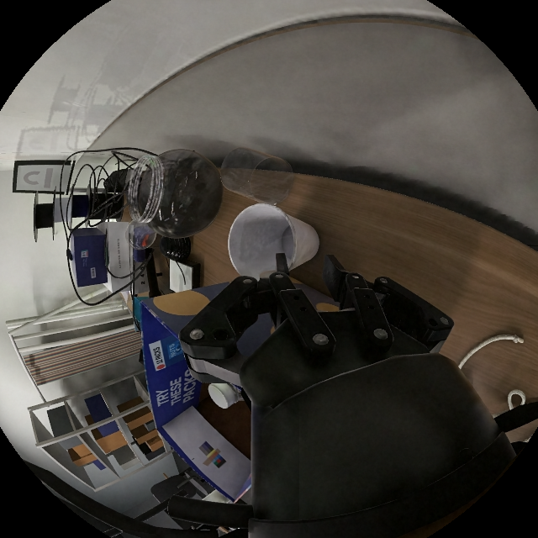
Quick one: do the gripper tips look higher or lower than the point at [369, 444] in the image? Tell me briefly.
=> In the image, the gripper tips appear higher than the point at [369, 444].
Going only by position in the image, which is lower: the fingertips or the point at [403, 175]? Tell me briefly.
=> In the image, the fingertips appear lower than the point at [403, 175].
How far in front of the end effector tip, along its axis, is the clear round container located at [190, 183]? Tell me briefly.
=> Still 7.2 inches.
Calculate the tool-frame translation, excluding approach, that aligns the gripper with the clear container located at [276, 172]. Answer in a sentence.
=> You'd go 0.5 inches left and 2.8 inches up.
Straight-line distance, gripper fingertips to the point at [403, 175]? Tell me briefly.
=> About 8.6 inches.
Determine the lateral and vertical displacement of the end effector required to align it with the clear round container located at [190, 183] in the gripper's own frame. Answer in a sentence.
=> Go 5.8 inches left and 2.3 inches up.
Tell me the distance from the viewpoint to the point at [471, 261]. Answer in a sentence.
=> The point at [471, 261] sits about 7.3 inches away.
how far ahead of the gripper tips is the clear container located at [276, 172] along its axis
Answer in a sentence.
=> It's 6.2 inches.
